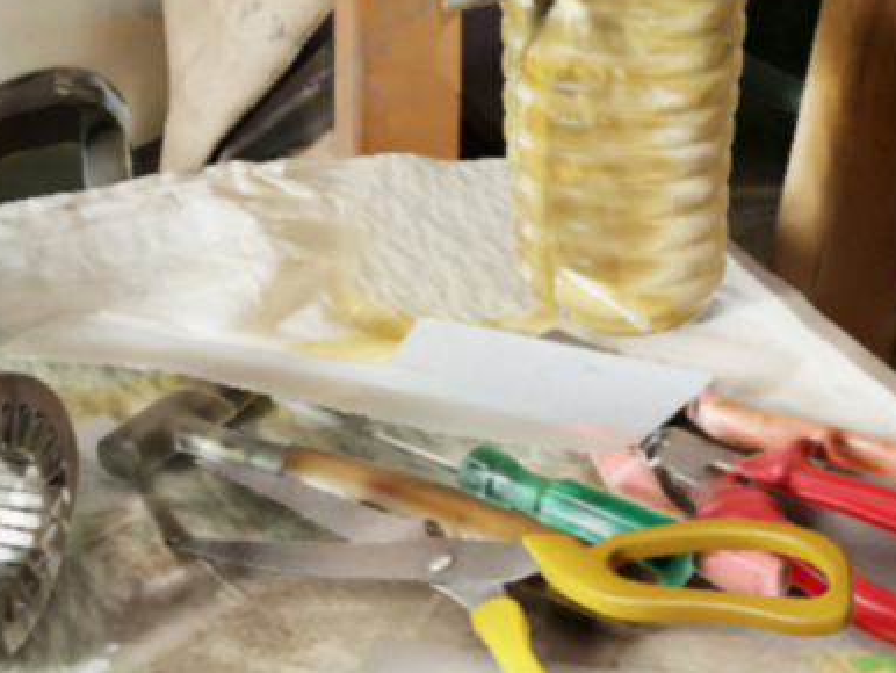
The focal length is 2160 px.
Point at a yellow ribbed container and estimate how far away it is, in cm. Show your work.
Position in the image: (616, 214)
Opposite edges: (506, 137), (732, 129)
Size in the image = √((732 − 506)² + (137 − 129)²) = 226 px
Actual size ≈ 8.7 cm
Distance = focal length × actual size / size in the image = 2160 × 8.7 / 226 = 83.2 cm
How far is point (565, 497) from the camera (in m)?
0.715
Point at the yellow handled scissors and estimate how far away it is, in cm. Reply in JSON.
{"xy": [381, 539], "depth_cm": 70.9}
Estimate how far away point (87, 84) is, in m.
1.162
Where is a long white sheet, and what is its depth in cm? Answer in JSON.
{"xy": [439, 379], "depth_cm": 80.0}
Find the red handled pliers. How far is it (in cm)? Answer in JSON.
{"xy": [669, 460], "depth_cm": 75.1}
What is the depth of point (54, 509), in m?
0.694
